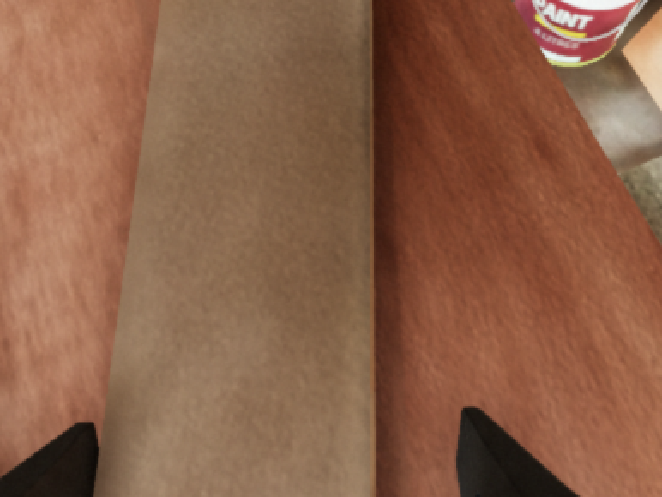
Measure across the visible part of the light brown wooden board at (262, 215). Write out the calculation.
Physical size ≈ 5.0 cm
Opposite edges: (132, 215), (373, 215)
Size in pixels = 373 - 132 = 241 px
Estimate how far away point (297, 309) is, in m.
0.133
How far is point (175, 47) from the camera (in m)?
0.157
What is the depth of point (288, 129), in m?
0.148
